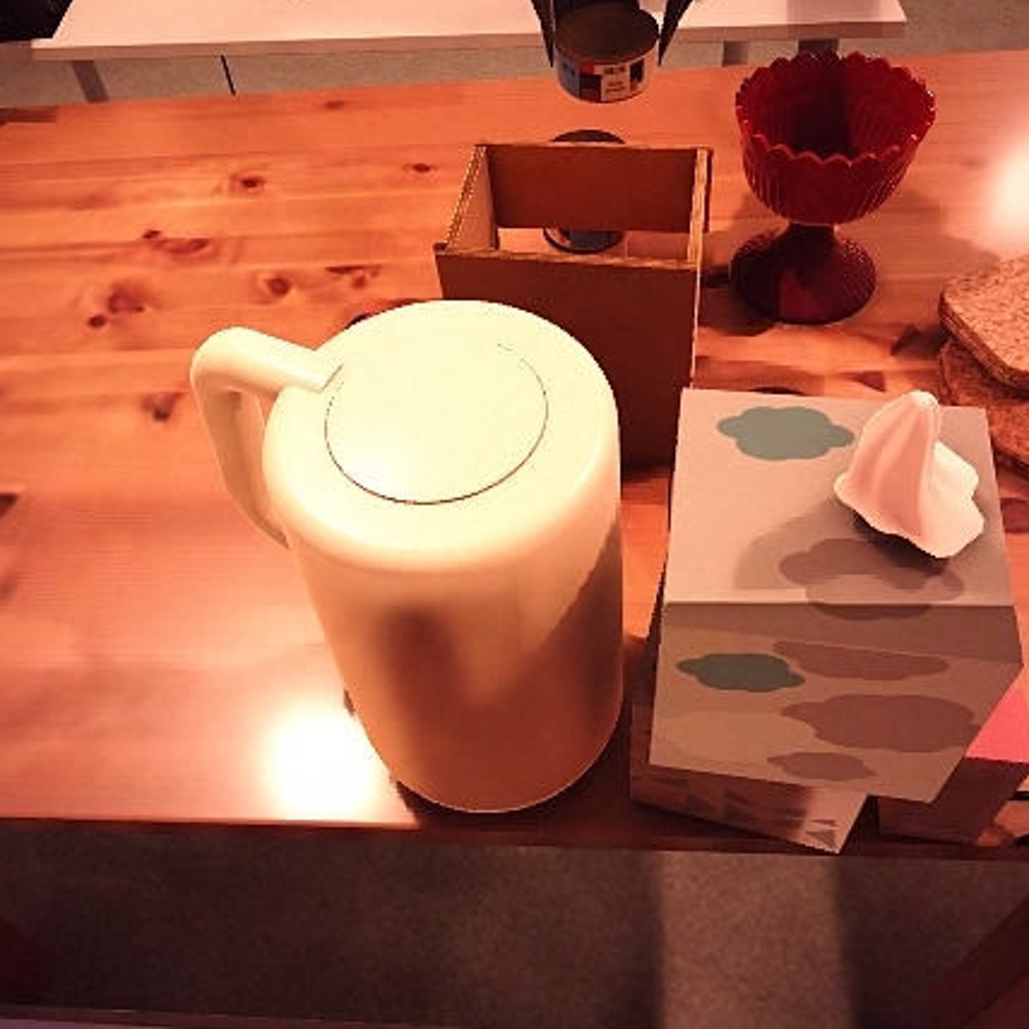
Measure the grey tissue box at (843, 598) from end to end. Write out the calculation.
Actual size ≈ 16.2 cm
Edges: (830, 788), (858, 399)
Size in the image = √((858 − 830)² + (788 − 399)²) = 390 px
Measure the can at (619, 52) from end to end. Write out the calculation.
Actual size ≈ 6.4 cm
Edges: (555, 52), (655, 52)
Size in the image = 655 − 555 = 100 px
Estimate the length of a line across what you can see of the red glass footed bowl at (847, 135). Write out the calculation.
Actual size ≈ 19.2 cm
Edges: (827, 324), (836, 50)
Size in the image = √((836 − 827)² + (324 − 50)²) = 274 px
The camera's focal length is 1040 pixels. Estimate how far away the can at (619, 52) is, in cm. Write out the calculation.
Depth = focal length × actual size ÷ size in the image = 1040 × 6.4 ÷ 100 = 66.6 cm
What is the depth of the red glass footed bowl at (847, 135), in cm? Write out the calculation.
Depth = focal length × actual size ÷ size in the image = 1040 × 19.2 ÷ 274 = 72.9 cm
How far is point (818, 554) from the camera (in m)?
0.372
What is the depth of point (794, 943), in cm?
119.0
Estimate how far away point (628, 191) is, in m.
0.678
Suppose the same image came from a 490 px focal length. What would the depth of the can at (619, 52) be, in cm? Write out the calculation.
Depth = focal length × actual size ÷ size in the image = 490 × 6.4 ÷ 100 = 31.4 cm
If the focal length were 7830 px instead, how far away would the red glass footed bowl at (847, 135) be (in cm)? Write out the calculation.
Depth = focal length × actual size ÷ size in the image = 7830 × 19.2 ÷ 274 = 548.7 cm
